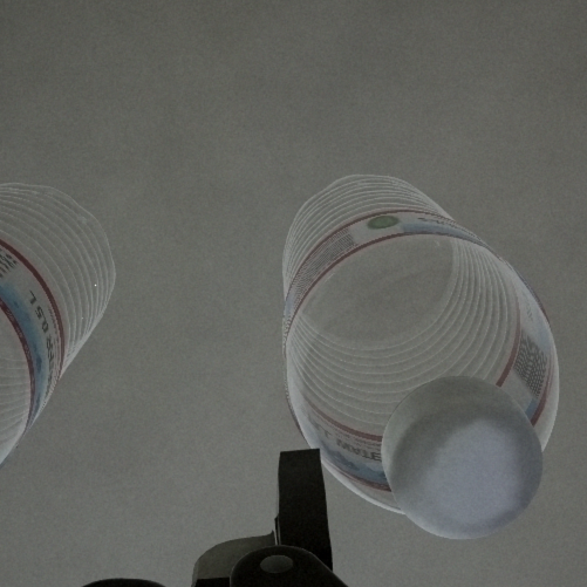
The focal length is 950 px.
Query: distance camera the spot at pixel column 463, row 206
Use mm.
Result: 353 mm
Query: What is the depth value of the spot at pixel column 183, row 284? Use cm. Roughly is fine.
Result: 36 cm
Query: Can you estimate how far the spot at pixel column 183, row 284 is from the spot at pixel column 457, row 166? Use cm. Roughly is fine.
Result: 11 cm
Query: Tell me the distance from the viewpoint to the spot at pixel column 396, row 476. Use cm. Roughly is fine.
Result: 17 cm
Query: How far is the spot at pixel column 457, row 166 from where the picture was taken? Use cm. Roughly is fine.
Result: 35 cm
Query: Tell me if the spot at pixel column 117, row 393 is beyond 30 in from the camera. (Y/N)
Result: N
